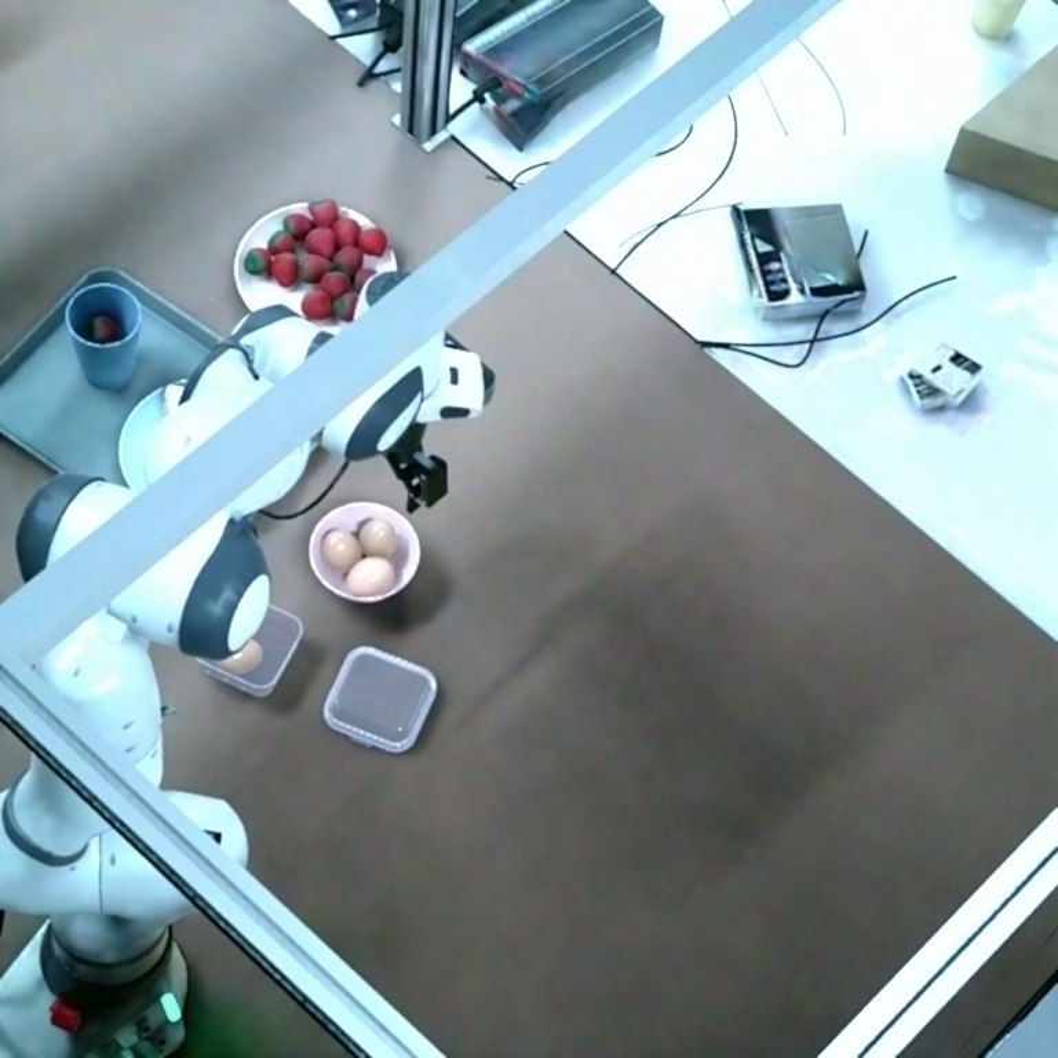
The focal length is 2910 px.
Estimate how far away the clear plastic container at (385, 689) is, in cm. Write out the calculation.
Actual size ≈ 10.3 cm
Edge pixels: (336, 680), (423, 720)
Size in pixels = √((423 − 336)² + (720 − 680)²) = 96 px
Distance from the camera = focal length × actual size ÷ size in pixels = 2910 × 10.3 ÷ 96 = 312.2 cm
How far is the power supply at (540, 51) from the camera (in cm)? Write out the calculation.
Actual size ≈ 12.6 cm
Edge pixels: (512, 15), (576, 99)
Size in pixels = √((576 − 512)² + (99 − 15)²) = 106 px
Distance from the camera = focal length × actual size ÷ size in pixels = 2910 × 12.6 ÷ 106 = 345.9 cm
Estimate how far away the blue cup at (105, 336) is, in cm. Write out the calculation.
Actual size ≈ 7.9 cm
Edge pixels: (73, 345), (140, 328)
Size in pixels = √((140 − 73)² + (345 − 328)²) = 69 px
Distance from the camera = focal length × actual size ÷ size in pixels = 2910 × 7.9 ÷ 69 = 333.2 cm
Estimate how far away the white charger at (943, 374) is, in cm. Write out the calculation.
Actual size ≈ 8.4 cm
Edge pixels: (913, 405), (964, 354)
Size in pixels = √((964 − 913)² + (405 − 354)²) = 72 px
Distance from the camera = focal length × actual size ÷ size in pixels = 2910 × 8.4 ÷ 72 = 339.5 cm
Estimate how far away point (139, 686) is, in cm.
239.9
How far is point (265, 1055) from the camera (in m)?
2.914
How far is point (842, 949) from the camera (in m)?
3.023
